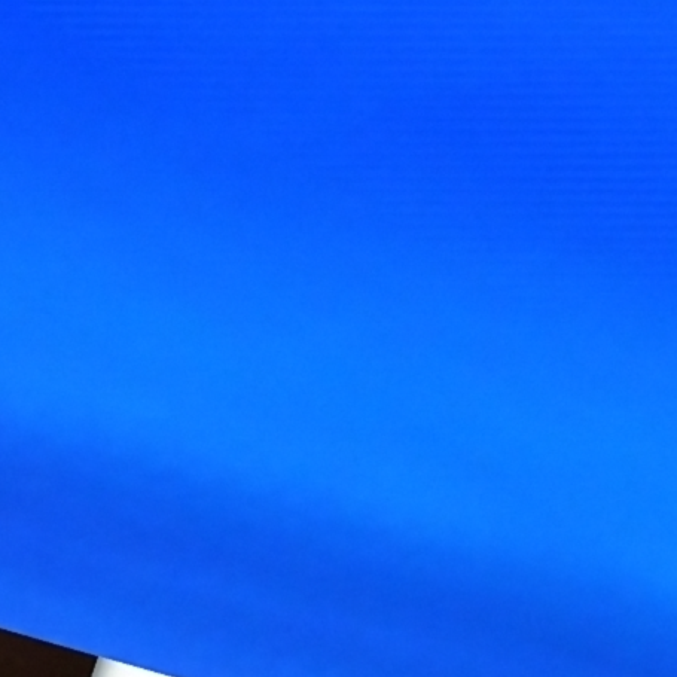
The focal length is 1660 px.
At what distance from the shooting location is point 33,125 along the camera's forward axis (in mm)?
83

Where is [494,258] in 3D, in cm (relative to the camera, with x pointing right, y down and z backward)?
(0.8, -0.4, -8.2)

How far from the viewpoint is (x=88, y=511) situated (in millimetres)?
72

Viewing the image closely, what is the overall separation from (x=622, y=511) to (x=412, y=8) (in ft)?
0.121

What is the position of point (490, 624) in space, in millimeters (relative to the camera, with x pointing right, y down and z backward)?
(6, 12, -72)

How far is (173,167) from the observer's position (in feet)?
0.272

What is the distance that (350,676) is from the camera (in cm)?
7.6

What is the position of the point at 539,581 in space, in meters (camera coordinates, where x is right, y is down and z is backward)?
(0.008, 0.010, -0.071)

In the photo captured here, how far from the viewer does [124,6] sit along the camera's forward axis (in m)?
0.092

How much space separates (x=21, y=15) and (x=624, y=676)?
47mm

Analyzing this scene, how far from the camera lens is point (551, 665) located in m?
0.073

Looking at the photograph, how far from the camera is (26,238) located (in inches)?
3.06

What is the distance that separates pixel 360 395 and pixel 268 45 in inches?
1.02

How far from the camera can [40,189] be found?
0.263 feet

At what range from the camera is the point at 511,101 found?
0.299 ft
